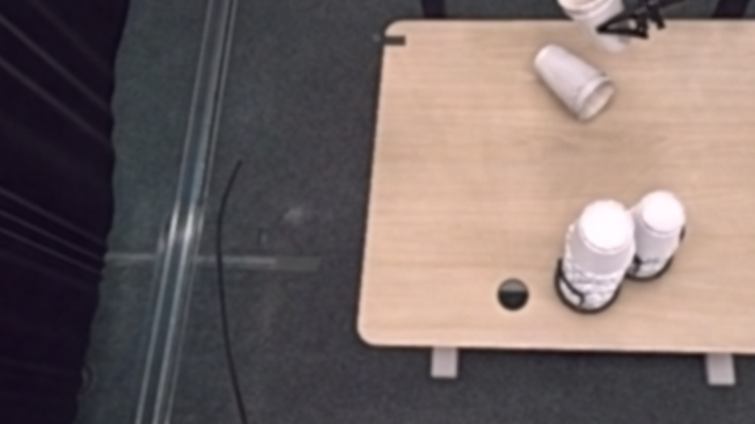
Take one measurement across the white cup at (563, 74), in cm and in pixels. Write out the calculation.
Real size ≈ 7.2 cm
Edges: (551, 89), (578, 58)
Size in the image = √((578 − 551)² + (89 − 58)²) = 41 px
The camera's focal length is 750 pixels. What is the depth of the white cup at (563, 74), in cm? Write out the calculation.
Depth = focal length × real size / size in the image = 750 × 7.2 / 41 = 131.7 cm
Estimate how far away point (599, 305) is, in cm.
118.2
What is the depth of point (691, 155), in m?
1.299
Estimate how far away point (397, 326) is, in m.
1.199
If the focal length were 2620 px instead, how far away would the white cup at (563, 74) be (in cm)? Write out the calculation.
Depth = focal length × real size / size in the image = 2620 × 7.2 / 41 = 460.1 cm
